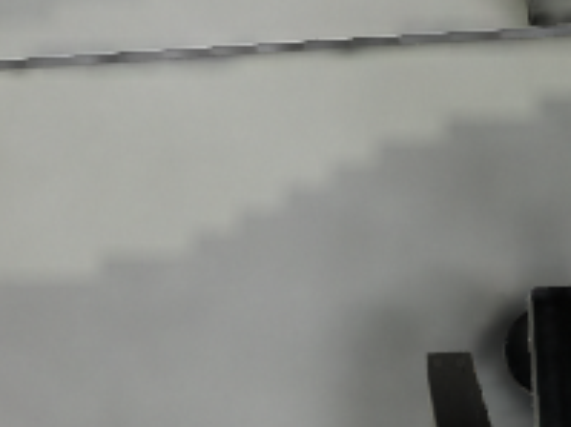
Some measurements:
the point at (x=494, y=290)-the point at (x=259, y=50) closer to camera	the point at (x=494, y=290)
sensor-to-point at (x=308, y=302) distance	23.5 cm
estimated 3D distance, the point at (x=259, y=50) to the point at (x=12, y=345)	9.2 cm
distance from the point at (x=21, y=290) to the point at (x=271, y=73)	7.8 cm
